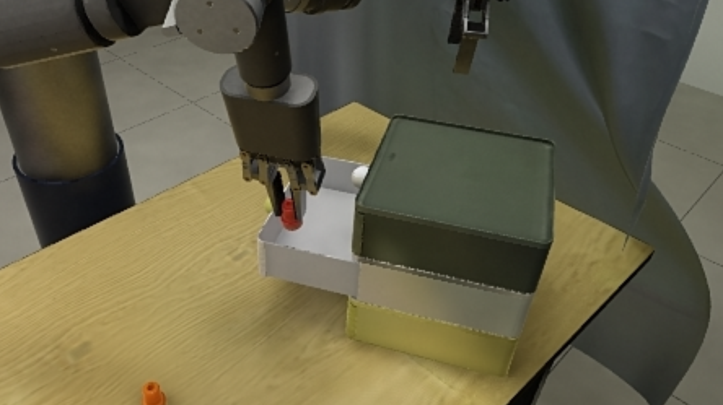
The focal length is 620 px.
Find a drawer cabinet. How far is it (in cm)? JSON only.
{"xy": [432, 236], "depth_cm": 63.9}
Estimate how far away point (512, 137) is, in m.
0.76
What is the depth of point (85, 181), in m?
0.98
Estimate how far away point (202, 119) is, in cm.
261.2
